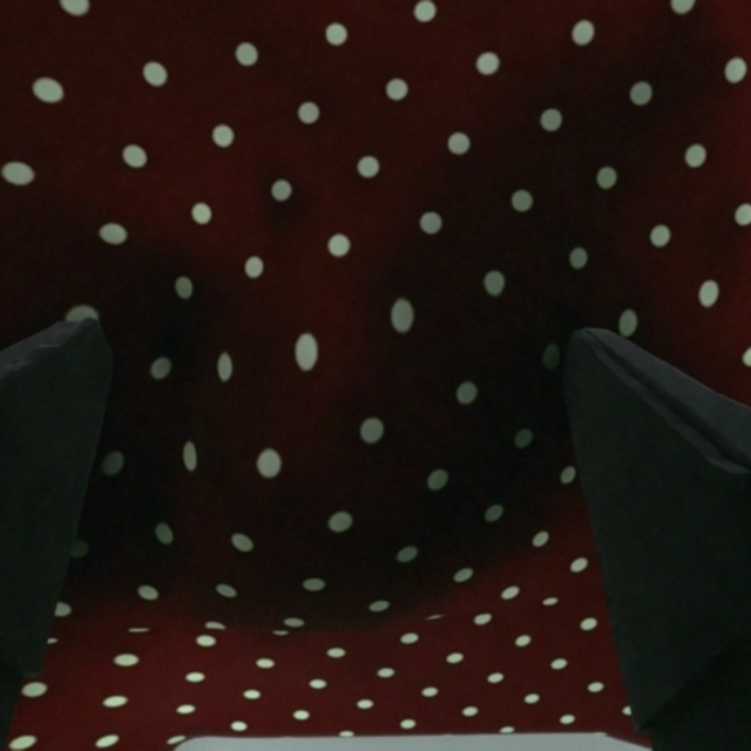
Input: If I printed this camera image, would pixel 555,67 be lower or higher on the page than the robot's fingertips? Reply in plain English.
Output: Pixel 555,67 is higher in the camera image.
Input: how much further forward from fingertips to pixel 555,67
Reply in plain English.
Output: Looking down the gripper's axis, the fingertips are behind pixel 555,67 by 0.037m.
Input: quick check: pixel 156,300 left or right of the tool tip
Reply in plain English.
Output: To center on pixel 156,300, the arm must translate left.
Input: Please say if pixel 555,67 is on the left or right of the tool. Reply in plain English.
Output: To center on pixel 555,67, the arm must translate right.
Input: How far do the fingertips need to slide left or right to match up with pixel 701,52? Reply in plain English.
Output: Seen from the wrist camera, pixel 701,52 is offset from the fingertips by 0.060m to the right.
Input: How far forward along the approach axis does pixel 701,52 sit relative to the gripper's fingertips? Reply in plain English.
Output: The along-axis distance from the fingertips to pixel 701,52 works out to 0.036m.
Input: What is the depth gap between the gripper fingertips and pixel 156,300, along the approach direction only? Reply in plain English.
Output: Along the gripper's pointing direction, pixel 156,300 lies ahead of the fingertips by 0.018m.
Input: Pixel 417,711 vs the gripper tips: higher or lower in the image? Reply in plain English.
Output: Pixel 417,711 is lower in the image.
